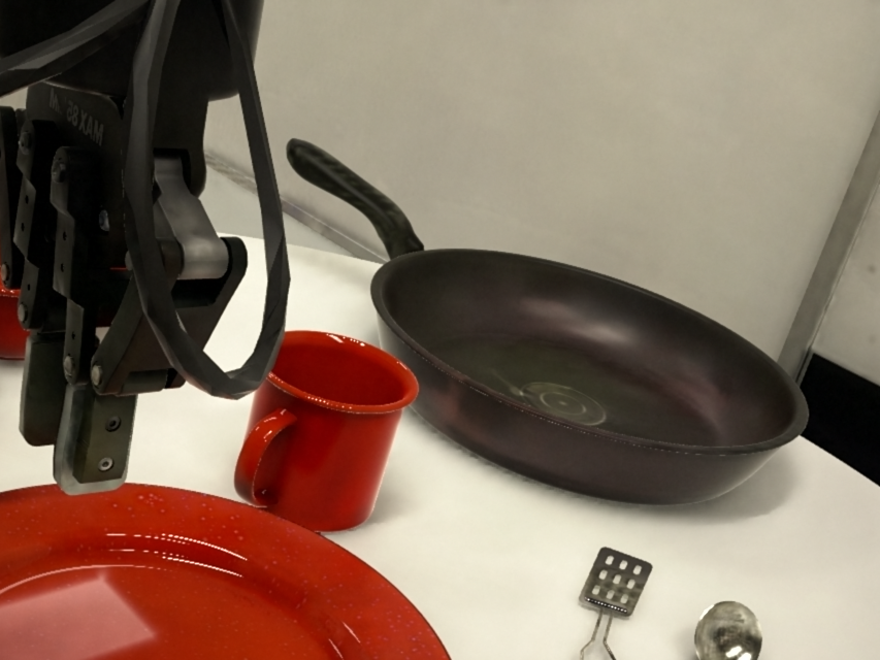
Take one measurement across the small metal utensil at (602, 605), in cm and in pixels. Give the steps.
Actual span: about 2.8 cm
Endpoints: (578, 596), (628, 616)
Span in the image = sqrt((628 - 578)^2 + (616 - 596)^2) = 54 px
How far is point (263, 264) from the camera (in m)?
1.025
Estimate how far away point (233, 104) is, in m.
1.768
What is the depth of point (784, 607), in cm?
71.9
